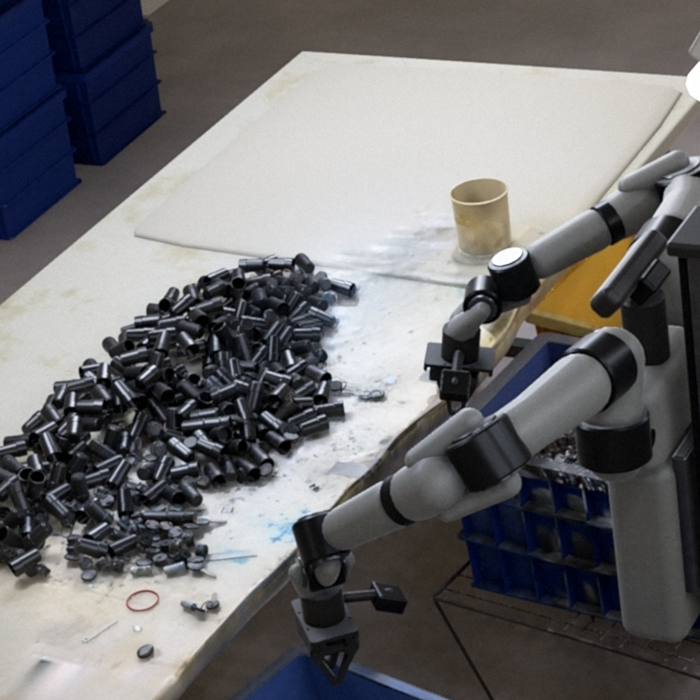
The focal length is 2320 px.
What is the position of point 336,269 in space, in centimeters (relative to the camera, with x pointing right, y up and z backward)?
(-2.3, 13.8, -399.5)

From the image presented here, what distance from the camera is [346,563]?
294.6 centimetres

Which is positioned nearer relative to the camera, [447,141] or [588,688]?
[588,688]

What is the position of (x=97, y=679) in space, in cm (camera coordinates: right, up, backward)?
(-33.5, -43.6, -306.3)

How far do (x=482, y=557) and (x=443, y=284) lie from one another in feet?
1.516

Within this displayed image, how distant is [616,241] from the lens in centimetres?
335.1

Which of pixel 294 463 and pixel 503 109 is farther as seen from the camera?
pixel 503 109

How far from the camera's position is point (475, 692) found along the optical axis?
413.5cm

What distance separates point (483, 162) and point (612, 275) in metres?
1.342

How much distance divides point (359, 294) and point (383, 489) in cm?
114.4

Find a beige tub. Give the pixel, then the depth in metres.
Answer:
[481,195], 3.982 metres

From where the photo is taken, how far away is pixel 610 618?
3778 mm

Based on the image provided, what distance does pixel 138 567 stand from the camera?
128.40 inches

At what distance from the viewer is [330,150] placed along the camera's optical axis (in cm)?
441.1

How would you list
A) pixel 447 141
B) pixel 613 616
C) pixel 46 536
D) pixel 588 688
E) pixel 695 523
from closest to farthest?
pixel 695 523 → pixel 46 536 → pixel 613 616 → pixel 588 688 → pixel 447 141

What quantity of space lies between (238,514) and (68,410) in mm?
412

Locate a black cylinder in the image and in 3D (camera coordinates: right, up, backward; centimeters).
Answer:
(94, 400), at (-39.0, -7.7, -353.9)

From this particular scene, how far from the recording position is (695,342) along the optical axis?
2.936m

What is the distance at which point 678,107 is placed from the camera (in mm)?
4377
